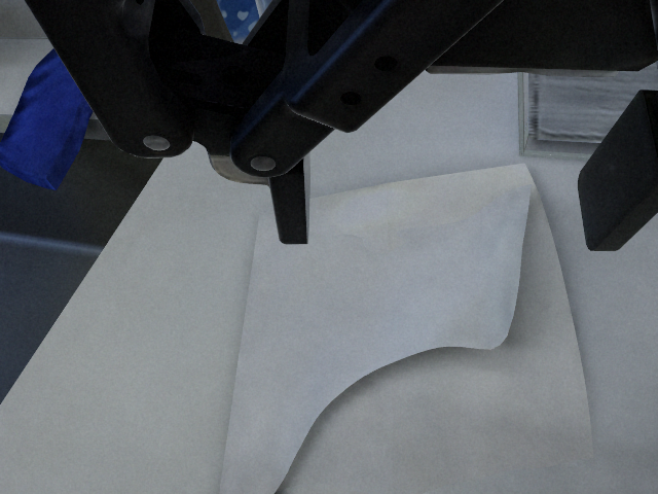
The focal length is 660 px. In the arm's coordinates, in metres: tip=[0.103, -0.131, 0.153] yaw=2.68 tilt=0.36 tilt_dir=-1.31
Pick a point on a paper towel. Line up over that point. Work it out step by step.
Paper towel: at (444, 294)
Spot straight below the gripper: (472, 412)
Error right in the image ≈ -0.005 m
Error up in the image ≈ 0.050 m
Image right, in the arm's axes = (cos(yaw), sin(yaw)) = (cos(2.68), sin(2.68)) = (-0.895, 0.445)
Image up, in the arm's axes = (-sin(yaw), cos(yaw)) = (-0.445, -0.895)
Move = error right * image right + error up * image up = -0.005 * (-0.895, 0.445) + 0.050 * (-0.445, -0.895) = (-0.018, -0.047) m
Goal = tip + move = (0.103, -0.131) + (-0.018, -0.047) = (0.085, -0.178) m
Length of the move = sqrt((-0.018)^2 + (-0.047)^2) = 0.050 m
Already lined up (within 0.02 m)? 0.050 >= 0.02, so no
